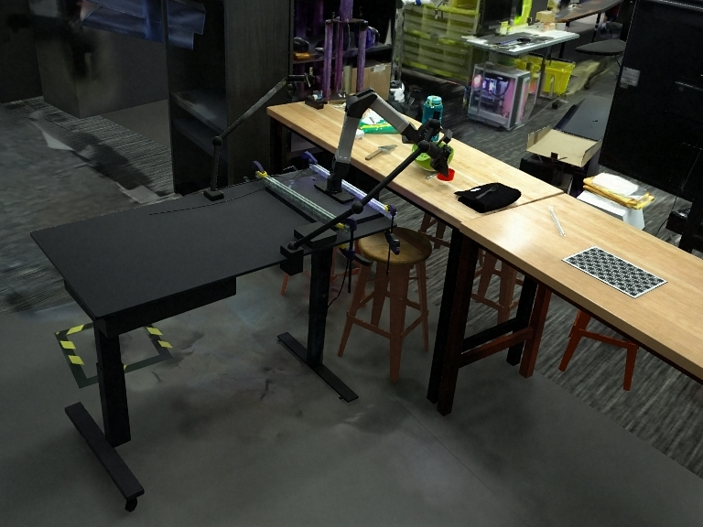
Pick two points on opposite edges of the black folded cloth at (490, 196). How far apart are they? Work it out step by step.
True size ≈ 23.4 cm
Opposite edges: (463, 204), (517, 190)
Size in pixels = √((517 − 463)² + (204 − 190)²) = 56 px
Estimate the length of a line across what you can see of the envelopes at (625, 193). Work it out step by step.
True size ≈ 37.5 cm
Opposite edges: (588, 177), (647, 203)
Size in pixels = √((647 − 588)² + (203 − 177)²) = 64 px
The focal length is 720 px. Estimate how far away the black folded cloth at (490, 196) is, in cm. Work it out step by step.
Depth = focal length × true size / size in pixels = 720 × 23.4 / 56 = 300.9 cm
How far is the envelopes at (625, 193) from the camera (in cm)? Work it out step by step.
Depth = focal length × true size / size in pixels = 720 × 37.5 / 64 = 421.9 cm
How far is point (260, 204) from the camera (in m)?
2.92
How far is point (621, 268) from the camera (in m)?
2.52
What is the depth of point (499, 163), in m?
3.33
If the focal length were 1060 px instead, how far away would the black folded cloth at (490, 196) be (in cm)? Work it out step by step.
Depth = focal length × true size / size in pixels = 1060 × 23.4 / 56 = 442.9 cm
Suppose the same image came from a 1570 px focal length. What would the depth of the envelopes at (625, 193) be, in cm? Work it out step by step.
Depth = focal length × true size / size in pixels = 1570 × 37.5 / 64 = 919.9 cm
